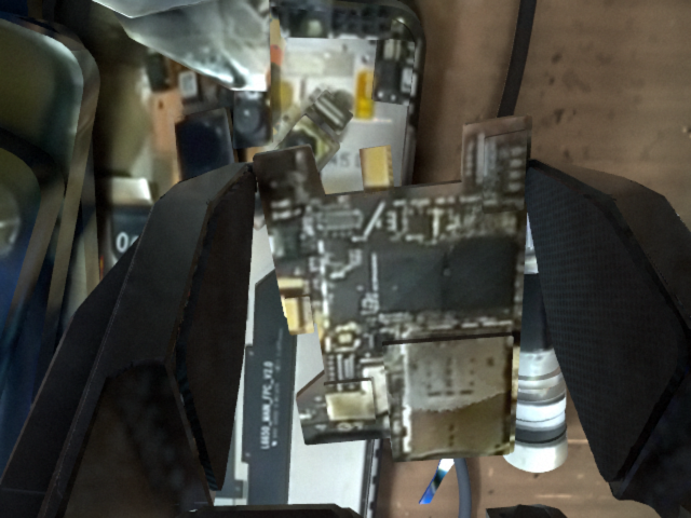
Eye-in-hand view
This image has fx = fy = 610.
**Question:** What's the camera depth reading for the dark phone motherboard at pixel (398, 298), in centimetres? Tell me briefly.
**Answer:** Approximately 11.4 cm.

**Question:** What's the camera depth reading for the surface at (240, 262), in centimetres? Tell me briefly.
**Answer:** Approximately 9.0 cm.

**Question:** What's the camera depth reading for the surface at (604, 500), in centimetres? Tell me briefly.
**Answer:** Approximately 17.7 cm.

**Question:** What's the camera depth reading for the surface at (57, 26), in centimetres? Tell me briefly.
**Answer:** Approximately 11.7 cm.

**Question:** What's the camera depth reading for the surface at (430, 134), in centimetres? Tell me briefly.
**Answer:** Approximately 14.2 cm.

